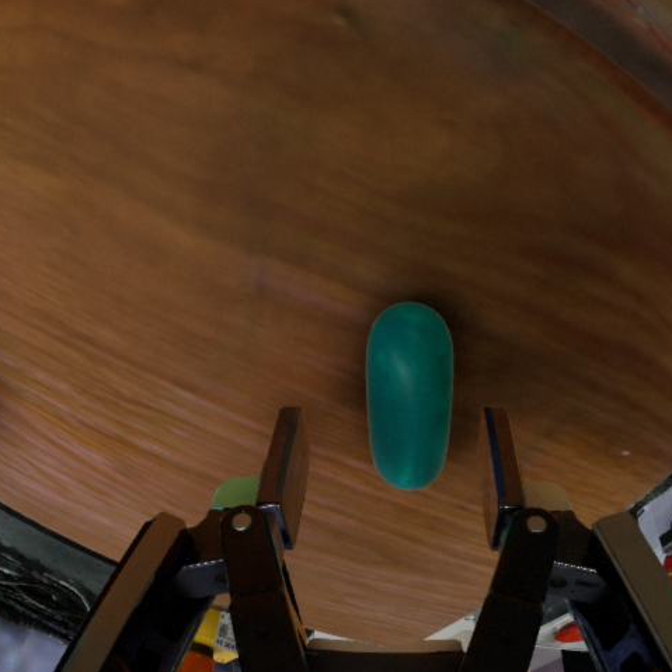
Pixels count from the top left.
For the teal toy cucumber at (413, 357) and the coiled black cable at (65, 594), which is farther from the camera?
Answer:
The coiled black cable
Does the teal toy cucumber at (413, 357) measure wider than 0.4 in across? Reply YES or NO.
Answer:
YES
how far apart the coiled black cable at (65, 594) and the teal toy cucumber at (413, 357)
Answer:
513 mm
